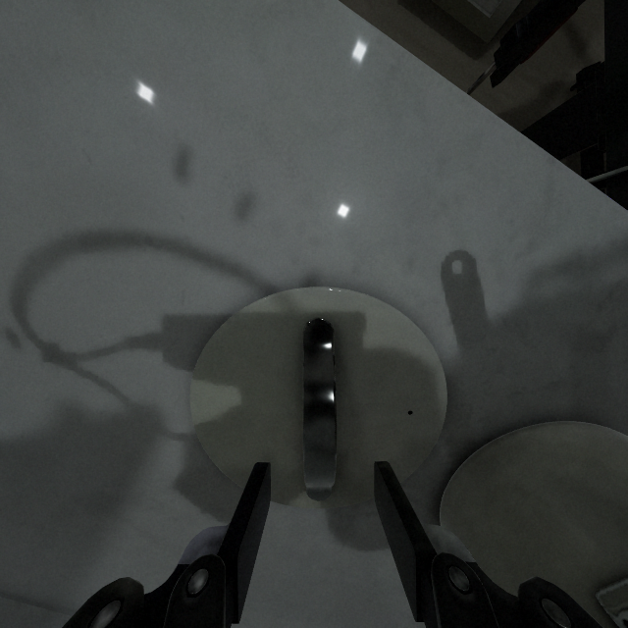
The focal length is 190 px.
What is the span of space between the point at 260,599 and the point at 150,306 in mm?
363

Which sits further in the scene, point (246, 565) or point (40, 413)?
point (40, 413)

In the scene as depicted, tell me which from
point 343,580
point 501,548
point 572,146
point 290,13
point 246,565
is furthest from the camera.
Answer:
point 572,146

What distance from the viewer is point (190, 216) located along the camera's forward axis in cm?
13.0

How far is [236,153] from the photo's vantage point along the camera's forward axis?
12.1 cm

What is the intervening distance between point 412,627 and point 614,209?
19.36 inches

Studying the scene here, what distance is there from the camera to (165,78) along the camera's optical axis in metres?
0.112

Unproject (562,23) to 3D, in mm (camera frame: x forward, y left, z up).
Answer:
(247, -326, 381)

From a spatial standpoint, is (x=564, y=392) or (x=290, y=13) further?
(x=564, y=392)

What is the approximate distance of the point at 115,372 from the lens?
6.17 inches

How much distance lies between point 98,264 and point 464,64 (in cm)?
154.8

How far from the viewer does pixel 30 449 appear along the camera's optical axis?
17.5 cm

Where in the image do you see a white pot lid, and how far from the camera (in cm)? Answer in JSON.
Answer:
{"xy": [362, 388], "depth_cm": 14.3}

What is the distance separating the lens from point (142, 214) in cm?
12.9

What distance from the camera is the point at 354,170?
12.3 cm

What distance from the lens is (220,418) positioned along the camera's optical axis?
0.491 feet

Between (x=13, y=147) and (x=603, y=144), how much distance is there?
607mm

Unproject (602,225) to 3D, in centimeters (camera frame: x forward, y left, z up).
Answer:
(13.2, -20.2, 6.2)
